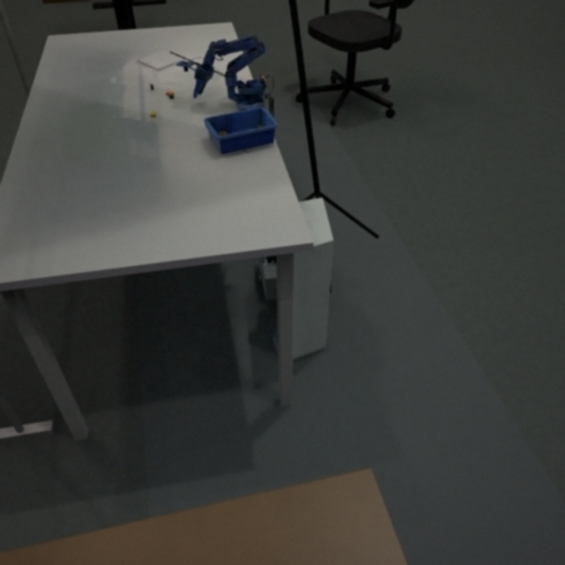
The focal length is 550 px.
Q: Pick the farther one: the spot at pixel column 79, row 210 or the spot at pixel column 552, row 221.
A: The spot at pixel column 552, row 221.
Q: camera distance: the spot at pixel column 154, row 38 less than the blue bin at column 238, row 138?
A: Nope.
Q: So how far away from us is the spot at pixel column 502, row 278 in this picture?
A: 2.32 metres.
